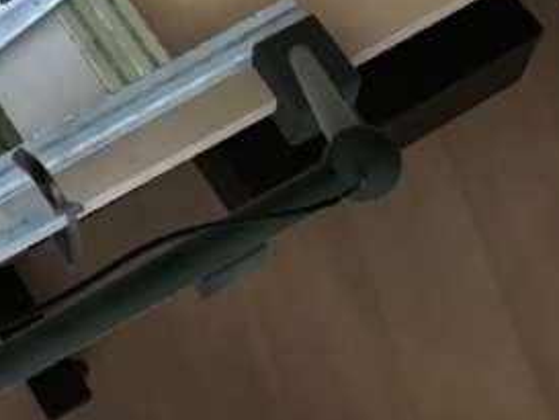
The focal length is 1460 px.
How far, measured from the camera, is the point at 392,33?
1.613 metres

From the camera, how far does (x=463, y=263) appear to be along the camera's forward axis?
2.256 metres

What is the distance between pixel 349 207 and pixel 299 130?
0.716 meters

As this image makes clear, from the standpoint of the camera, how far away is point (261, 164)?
201.9 centimetres

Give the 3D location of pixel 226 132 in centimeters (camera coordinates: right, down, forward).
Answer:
(-5.7, -8.3, 156.3)

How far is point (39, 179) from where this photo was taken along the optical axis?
142.5 cm

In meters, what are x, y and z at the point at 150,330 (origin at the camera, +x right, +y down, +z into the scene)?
(-0.191, 0.180, 2.172)

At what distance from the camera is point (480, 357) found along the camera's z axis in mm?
2200

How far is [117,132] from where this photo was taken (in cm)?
152.9

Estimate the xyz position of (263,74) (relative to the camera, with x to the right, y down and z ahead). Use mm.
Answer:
(-17, -145, 1568)

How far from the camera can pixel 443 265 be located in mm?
2252

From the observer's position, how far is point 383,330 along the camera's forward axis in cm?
220.3

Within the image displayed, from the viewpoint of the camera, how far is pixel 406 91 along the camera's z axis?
6.830 ft
